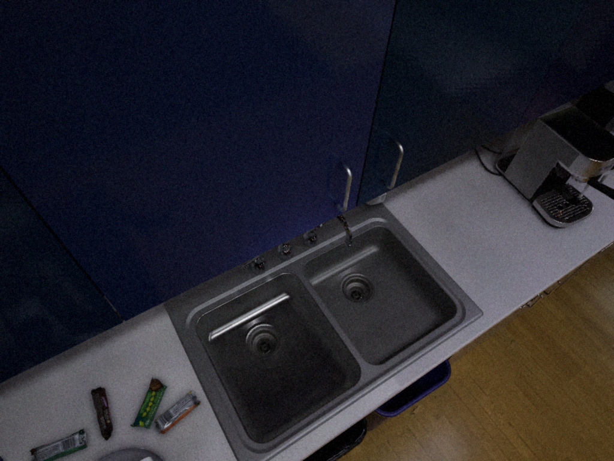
What's the range from the camera to the orange snack bar at (x=176, y=412)?
approx. 43.2 inches
Does the green yellow snack bar at (x=144, y=416) appear closer to the camera than the drip tray at (x=548, y=208) in this picture?
yes
Out of point (x=259, y=438) and point (x=471, y=20), which one is the farther away?
point (x=259, y=438)
Is the dark brown snack bar at (x=100, y=407) out past 20 inches from the camera?
yes
